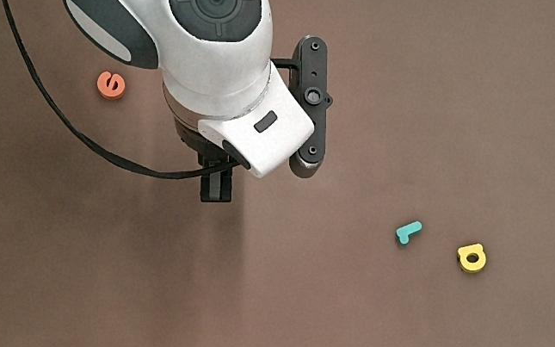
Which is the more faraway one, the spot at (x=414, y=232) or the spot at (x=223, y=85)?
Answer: spot at (x=414, y=232)
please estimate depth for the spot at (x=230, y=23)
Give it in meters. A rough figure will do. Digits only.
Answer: 1.2
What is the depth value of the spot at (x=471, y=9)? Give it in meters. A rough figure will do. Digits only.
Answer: 1.7
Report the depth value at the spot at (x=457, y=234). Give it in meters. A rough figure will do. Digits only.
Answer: 1.6
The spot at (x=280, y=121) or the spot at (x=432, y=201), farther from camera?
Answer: spot at (x=432, y=201)
